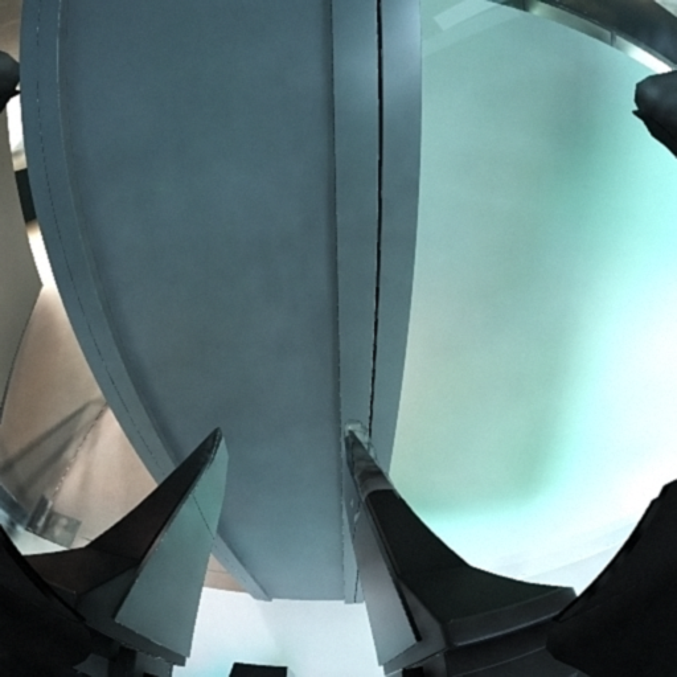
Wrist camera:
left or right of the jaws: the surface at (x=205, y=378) I'd say left.
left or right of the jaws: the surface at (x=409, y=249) I'd say right.
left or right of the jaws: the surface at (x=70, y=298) I'd say left.
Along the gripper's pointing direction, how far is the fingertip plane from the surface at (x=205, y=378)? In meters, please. Still 0.169 meters.
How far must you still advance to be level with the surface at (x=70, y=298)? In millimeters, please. 159 millimeters from the fingertips.
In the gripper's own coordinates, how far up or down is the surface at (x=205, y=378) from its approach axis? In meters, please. It's 0.095 meters down in the gripper's frame.
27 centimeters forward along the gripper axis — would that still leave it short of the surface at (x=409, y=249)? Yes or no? No
